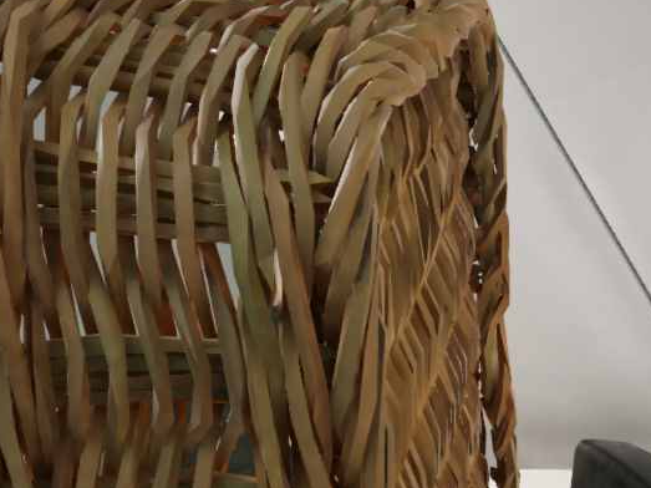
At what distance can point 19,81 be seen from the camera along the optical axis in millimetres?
126

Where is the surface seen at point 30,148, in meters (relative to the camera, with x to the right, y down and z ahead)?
(-0.039, -0.013, 0.128)

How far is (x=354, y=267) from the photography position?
5.12 inches

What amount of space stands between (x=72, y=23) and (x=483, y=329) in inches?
6.72

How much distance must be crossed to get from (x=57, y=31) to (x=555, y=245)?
0.699 metres

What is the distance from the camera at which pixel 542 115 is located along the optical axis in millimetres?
743

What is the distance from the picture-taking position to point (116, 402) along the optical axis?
0.442ft

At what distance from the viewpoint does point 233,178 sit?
12.9 centimetres

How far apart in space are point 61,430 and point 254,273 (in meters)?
0.037

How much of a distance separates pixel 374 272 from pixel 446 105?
95 millimetres

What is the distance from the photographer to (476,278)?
273 mm

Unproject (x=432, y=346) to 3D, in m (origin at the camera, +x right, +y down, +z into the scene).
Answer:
(0.021, 0.020, 0.203)

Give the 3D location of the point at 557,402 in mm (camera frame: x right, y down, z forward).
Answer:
(198, 136, 896)

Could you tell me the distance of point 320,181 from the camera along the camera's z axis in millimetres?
131

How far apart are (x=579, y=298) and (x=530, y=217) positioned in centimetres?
7.5

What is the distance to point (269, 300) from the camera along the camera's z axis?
0.438 feet

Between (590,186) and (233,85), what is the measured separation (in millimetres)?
641

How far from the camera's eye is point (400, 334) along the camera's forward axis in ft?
0.602
